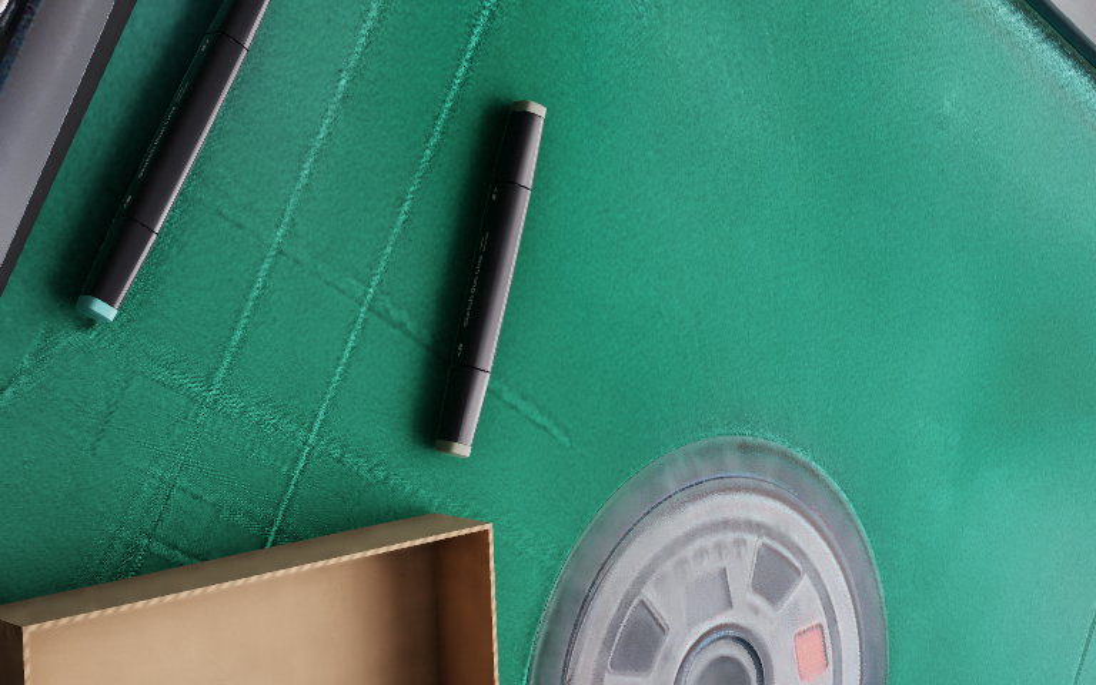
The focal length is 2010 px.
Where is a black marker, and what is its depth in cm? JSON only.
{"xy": [106, 294], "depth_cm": 72.7}
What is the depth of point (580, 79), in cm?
88.7
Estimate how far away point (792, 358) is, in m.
0.982
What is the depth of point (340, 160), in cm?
80.7
